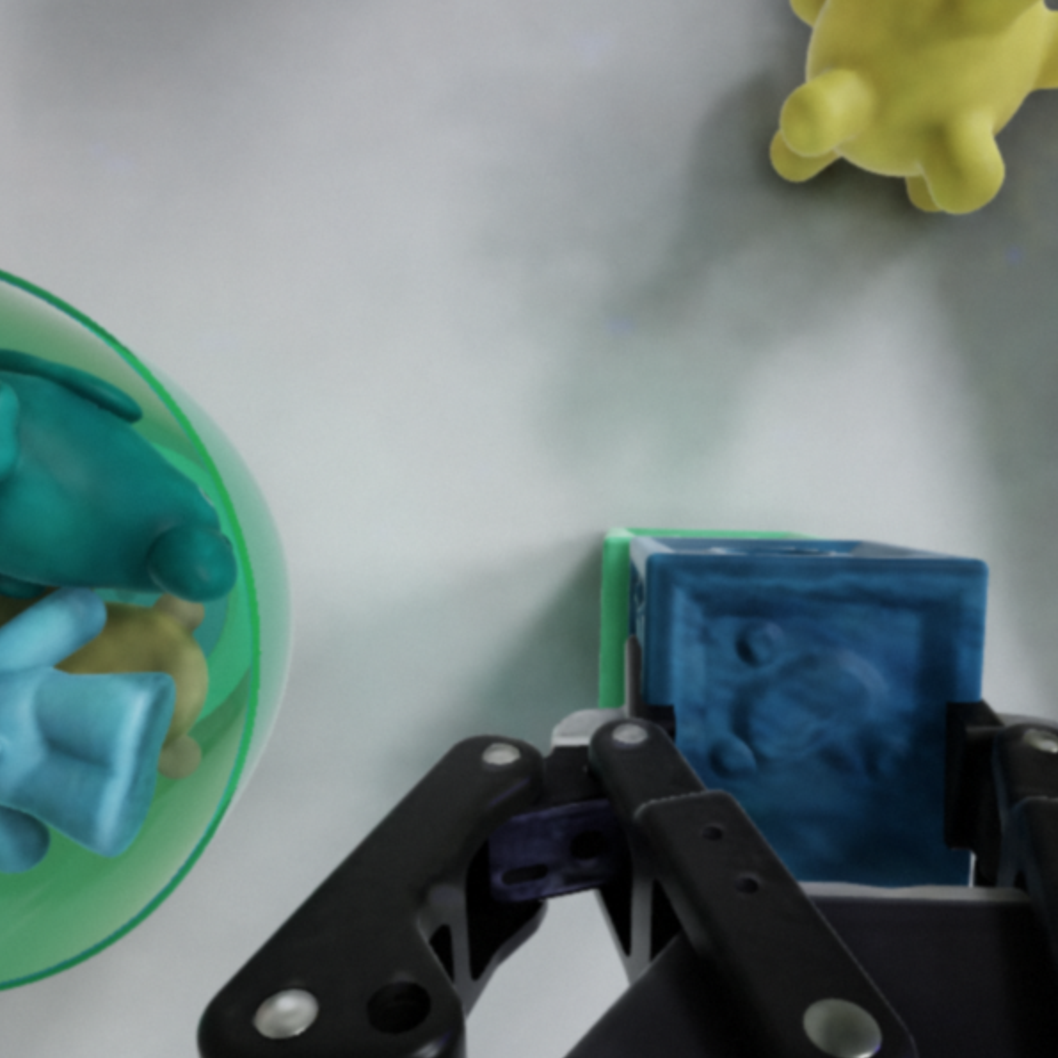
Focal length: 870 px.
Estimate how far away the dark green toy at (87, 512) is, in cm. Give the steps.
Actual span ≈ 4.7 cm
Opposite edges: (58, 586), (132, 398)
Span in pixels = √((132 - 58)² + (586 - 398)²) = 202 px
Distance = focal length · actual span / span in pixels = 870 · 4.7 / 202 = 20.2 cm
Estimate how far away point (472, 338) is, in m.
0.24
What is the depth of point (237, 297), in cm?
24.6
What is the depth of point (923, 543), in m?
0.24
